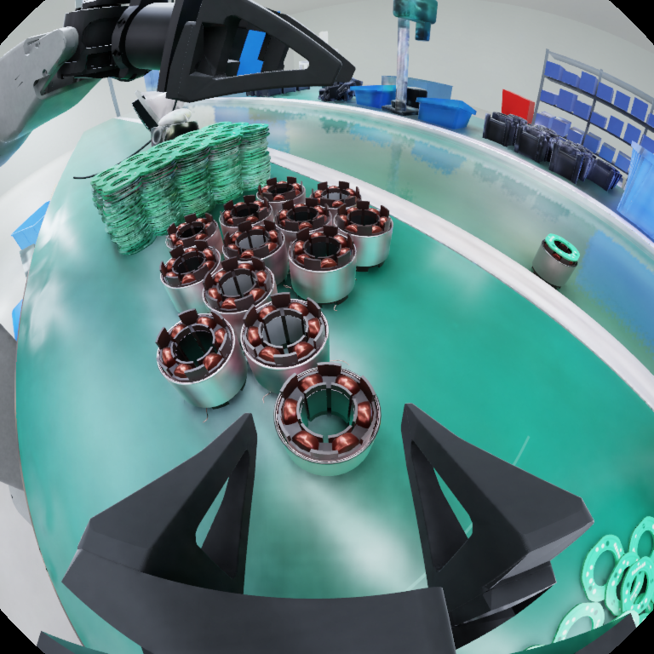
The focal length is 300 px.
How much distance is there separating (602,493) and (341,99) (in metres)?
1.152

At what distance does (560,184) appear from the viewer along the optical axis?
0.411m

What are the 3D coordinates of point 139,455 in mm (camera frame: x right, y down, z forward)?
(-108, 74, 137)

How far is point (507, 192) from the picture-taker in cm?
39.2

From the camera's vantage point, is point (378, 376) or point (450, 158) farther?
point (450, 158)

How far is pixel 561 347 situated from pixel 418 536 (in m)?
0.172

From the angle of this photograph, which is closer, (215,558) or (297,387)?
(215,558)

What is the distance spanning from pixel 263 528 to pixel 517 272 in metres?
0.270

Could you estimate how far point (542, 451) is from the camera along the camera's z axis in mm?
132

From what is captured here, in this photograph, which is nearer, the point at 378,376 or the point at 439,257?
the point at 378,376

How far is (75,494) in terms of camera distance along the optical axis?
4.50 inches

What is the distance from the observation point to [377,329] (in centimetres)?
19.2

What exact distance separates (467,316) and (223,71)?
22.0 centimetres

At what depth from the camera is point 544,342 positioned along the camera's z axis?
0.180 m

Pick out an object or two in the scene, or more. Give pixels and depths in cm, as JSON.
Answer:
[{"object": "bare stator", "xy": [194, 352], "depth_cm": 16.0}, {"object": "copper wound silver stator", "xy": [347, 450], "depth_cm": 11.0}, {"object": "board panel", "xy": [201, 132], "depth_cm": 29.7}]

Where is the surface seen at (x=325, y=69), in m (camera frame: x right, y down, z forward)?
(-0.001, -0.127, 0.108)

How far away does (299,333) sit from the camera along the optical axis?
16.5 cm

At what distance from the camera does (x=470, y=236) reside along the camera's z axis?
10.21 inches
